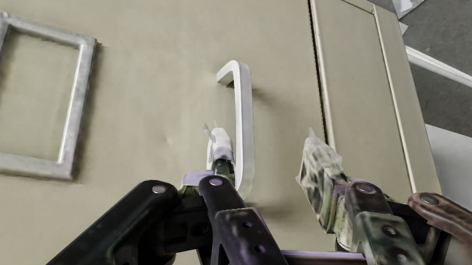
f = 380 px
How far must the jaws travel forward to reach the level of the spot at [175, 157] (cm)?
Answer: About 4 cm, forward only.
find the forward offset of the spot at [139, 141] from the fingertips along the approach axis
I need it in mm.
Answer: 40 mm forward.
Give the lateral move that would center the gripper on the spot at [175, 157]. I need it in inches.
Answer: 2 in to the left or so.
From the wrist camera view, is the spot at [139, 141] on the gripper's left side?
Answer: yes
